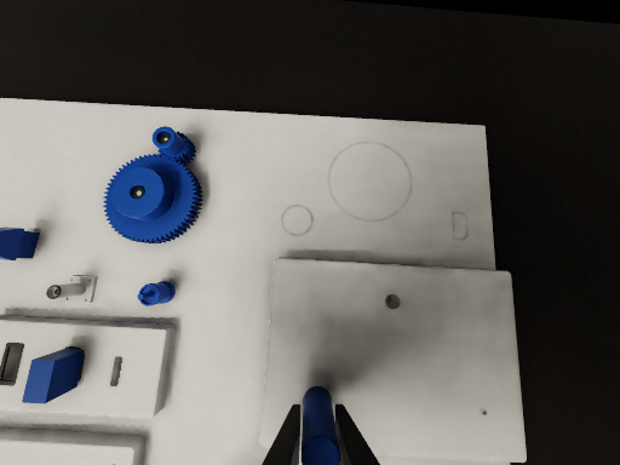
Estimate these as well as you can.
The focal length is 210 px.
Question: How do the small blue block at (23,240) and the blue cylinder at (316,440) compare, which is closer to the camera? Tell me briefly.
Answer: The blue cylinder is the nearer one.

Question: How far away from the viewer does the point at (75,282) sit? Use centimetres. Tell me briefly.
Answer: Close to 14.4 centimetres.

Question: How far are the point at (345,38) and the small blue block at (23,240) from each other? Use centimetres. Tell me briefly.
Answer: It comes to 28.4 centimetres.

